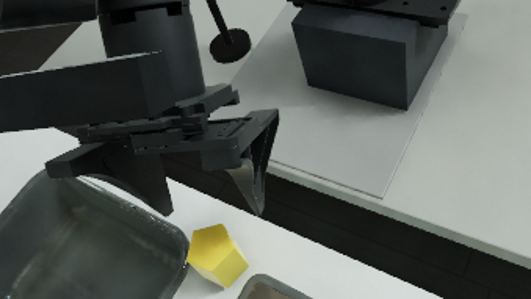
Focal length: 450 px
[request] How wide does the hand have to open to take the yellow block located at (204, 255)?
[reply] About 5.4 cm, judging by the image.
